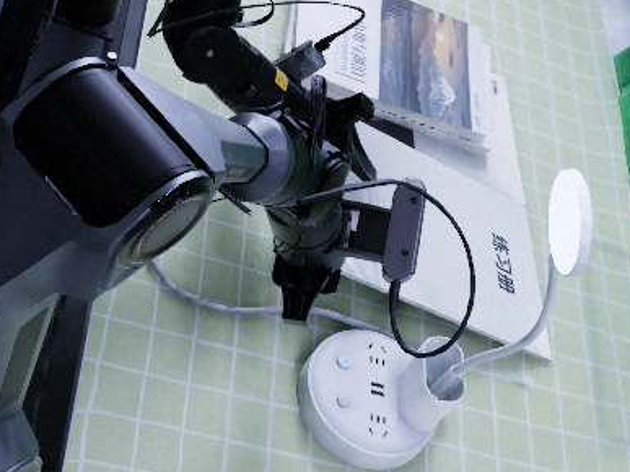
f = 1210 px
Query: Which object lies further away from the lens, the lamp cord at (157, 266) or the white book at (430, 131)?
Result: the white book
Query: Distance from camera: which is greater, the spot at (21, 132) or the spot at (481, 443)?
Result: the spot at (481, 443)
Query: What's the as-the-crow-flies distance from the spot at (551, 118) to the white book at (430, 131), in cm?
Result: ~22 cm
Query: If you measured straight from the spot at (21, 132) to the white desk lamp at (370, 389) with a ruler, what would you get, in cm?
Result: ~56 cm
Query: Depth check: which is nearer the camera, the spot at (608, 220) or the white desk lamp at (370, 389)?
Result: the white desk lamp at (370, 389)
